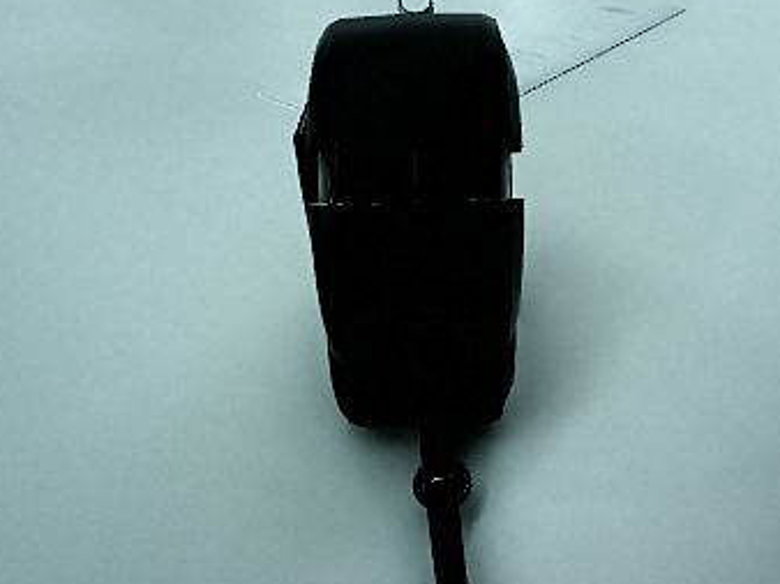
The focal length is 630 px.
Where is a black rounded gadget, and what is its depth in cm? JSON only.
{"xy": [453, 114], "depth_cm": 11.3}
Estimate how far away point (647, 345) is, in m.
0.173
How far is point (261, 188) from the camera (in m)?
0.248
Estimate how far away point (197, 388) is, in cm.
16.2
